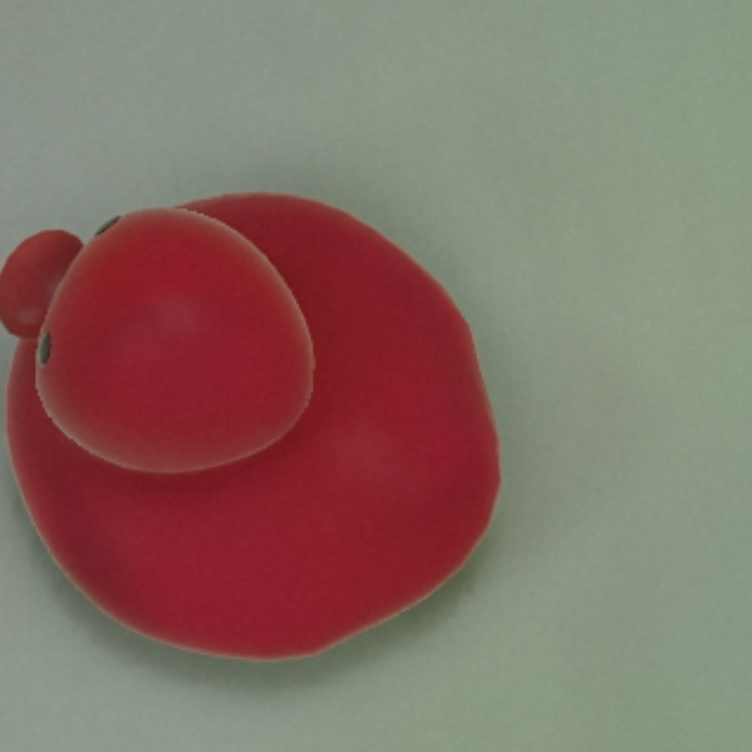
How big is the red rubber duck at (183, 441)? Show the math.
Actual size ≈ 5.0 cm
Edge pixels: (14, 475), (483, 381)
Size in the image = sqrt((483 - 14)^2 + (475 - 381)^2) = 478 px
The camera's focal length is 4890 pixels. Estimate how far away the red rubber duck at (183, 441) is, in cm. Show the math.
Distance = focal length * actual size / size in the image = 4890 * 5.0 / 478 = 51.2 cm
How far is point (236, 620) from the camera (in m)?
0.50
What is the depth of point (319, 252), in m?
0.51
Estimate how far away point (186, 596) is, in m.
0.50
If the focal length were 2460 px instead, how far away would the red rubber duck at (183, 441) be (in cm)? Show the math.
Distance = focal length * actual size / size in the image = 2460 * 5.0 / 478 = 25.7 cm
